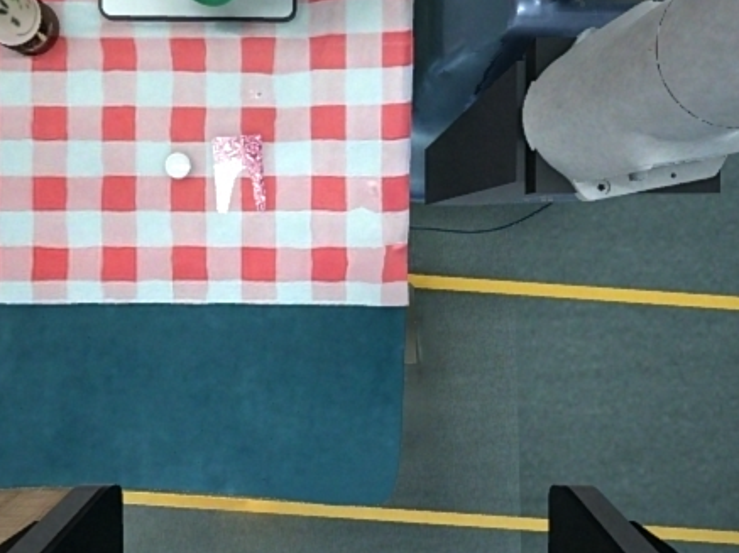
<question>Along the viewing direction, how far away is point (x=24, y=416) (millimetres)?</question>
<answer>Roughly 376 millimetres.</answer>
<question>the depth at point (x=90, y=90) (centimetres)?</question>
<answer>That's 31.8 centimetres.</answer>
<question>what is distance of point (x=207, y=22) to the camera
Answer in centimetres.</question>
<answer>31.7 centimetres.</answer>
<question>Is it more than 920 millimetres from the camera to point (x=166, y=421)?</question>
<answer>no</answer>
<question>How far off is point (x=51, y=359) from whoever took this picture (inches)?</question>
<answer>Approximately 14.5 inches.</answer>
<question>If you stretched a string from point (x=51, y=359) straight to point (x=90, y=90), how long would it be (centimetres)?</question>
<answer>Close to 31.5 centimetres.</answer>
